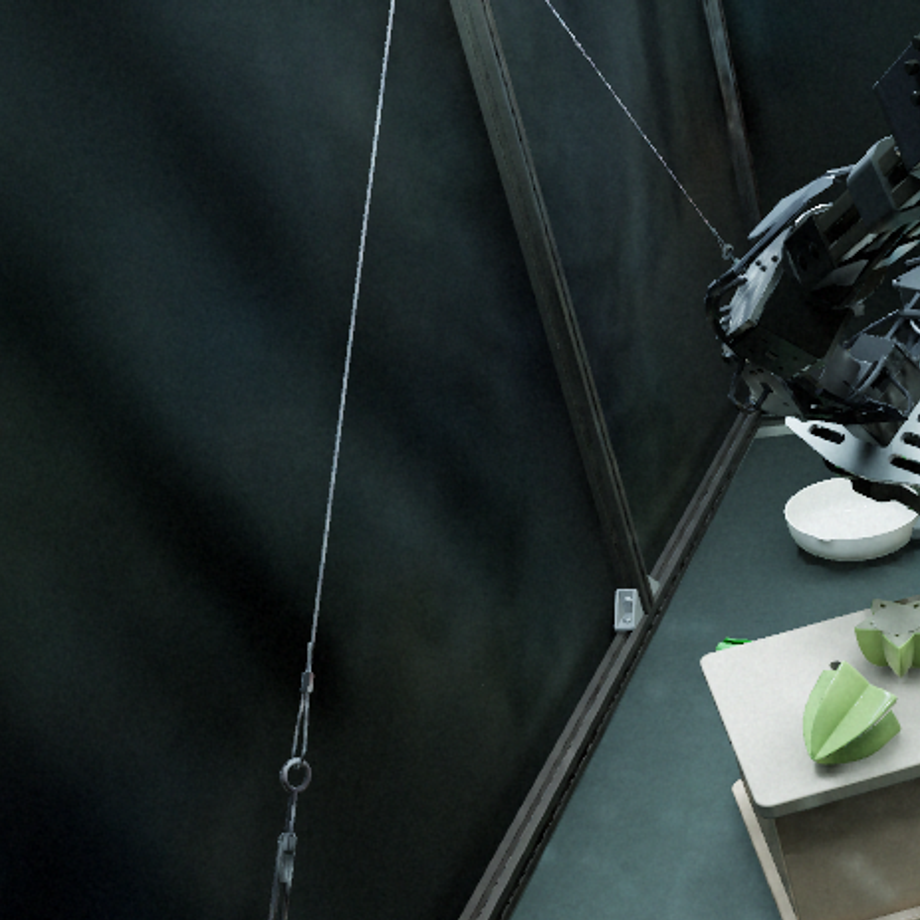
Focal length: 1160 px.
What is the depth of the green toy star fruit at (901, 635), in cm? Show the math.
True size ≈ 4.2 cm
Endpoints: (901, 605), (901, 677)
Apparent size = 677 - 605 = 72 px
Distance = focal length × true size / apparent size = 1160 × 4.2 / 72 = 67.7 cm
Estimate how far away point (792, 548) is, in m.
1.04
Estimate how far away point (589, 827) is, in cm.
77.2
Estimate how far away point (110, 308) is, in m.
0.50
